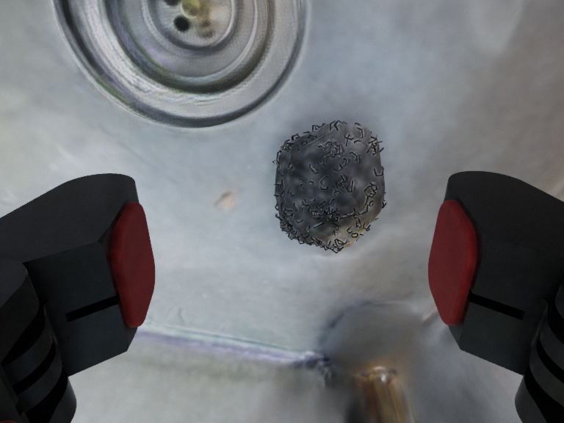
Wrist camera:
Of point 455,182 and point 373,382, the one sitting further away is point 373,382.
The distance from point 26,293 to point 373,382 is 360 millimeters.
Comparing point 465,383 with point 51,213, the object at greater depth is point 465,383.
